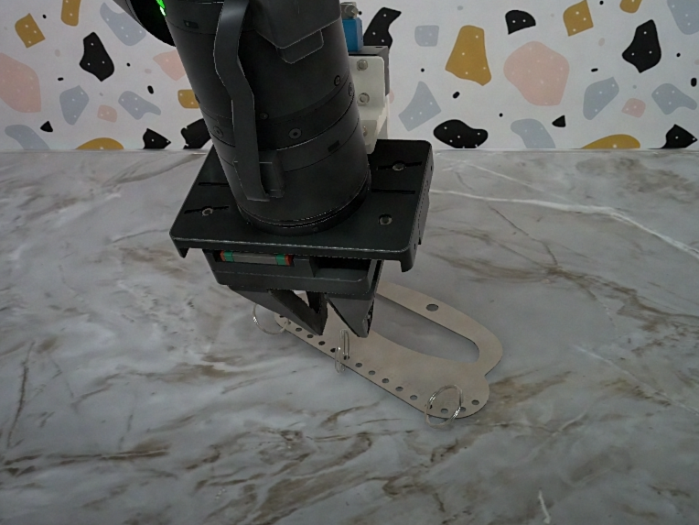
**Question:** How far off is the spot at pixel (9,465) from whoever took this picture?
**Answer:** About 0.368 m.

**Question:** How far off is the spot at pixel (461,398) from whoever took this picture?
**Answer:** About 0.364 m.

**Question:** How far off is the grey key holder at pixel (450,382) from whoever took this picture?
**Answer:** About 0.395 m.

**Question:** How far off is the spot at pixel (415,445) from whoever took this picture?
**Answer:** About 0.362 m.

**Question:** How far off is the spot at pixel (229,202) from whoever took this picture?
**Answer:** About 0.313 m.

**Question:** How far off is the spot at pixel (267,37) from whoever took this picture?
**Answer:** About 0.219 m.

